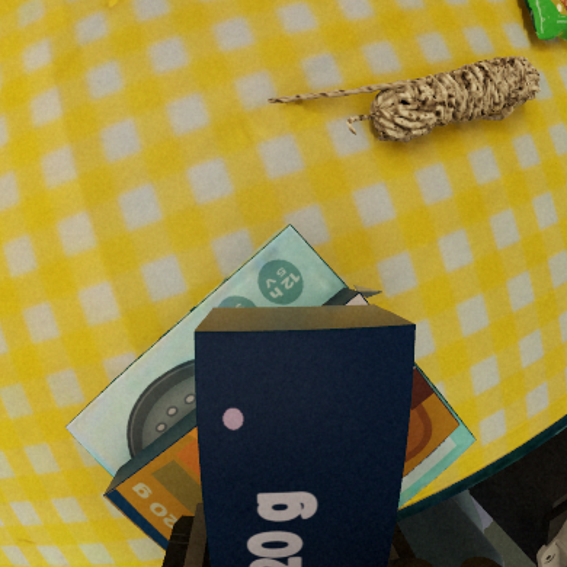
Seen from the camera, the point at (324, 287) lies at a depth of 0.18 m.
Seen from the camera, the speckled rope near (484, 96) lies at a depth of 0.25 m.
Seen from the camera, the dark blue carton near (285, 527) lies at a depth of 0.09 m.
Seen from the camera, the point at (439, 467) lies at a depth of 0.20 m.
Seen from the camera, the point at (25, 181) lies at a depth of 0.25 m.
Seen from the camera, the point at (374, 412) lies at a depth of 0.09 m.
